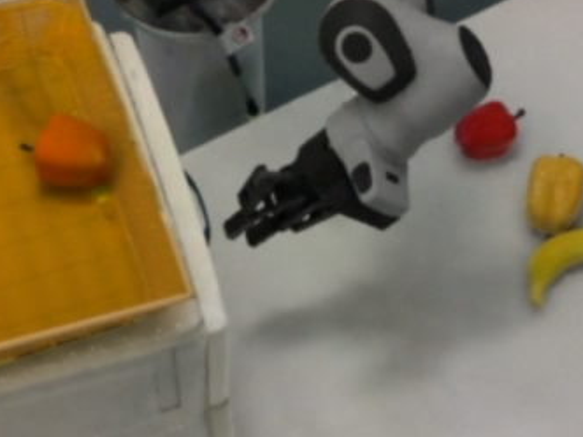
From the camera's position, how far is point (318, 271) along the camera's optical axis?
6.624 feet

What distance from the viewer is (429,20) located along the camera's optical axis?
1.691 metres

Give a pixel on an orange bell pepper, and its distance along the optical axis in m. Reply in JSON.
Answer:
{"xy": [53, 150], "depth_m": 1.624}

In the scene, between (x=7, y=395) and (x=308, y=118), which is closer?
(x=7, y=395)

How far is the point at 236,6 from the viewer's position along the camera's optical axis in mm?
2246

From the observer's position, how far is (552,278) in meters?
1.992

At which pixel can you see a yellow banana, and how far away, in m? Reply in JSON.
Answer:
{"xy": [545, 267], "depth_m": 1.981}

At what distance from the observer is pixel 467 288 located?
200.2cm

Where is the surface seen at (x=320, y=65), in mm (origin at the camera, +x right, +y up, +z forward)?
(55, 289, 3153)

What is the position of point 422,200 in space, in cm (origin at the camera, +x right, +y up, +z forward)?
(16.3, 2.2, 207.4)

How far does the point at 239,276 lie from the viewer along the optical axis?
201.7 cm

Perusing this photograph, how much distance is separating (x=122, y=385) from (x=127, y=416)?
0.233 feet

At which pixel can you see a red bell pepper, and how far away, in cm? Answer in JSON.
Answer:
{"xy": [492, 134], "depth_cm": 206.3}

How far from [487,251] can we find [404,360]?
185 millimetres

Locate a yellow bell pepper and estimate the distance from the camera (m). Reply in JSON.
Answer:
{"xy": [555, 209], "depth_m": 2.004}

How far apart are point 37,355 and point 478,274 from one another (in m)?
0.642

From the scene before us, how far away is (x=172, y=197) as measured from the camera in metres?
1.708

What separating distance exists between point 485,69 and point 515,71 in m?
0.503

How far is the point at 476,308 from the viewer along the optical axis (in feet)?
6.520

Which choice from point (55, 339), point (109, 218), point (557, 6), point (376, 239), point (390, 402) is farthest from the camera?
point (557, 6)

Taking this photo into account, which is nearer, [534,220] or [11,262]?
[11,262]
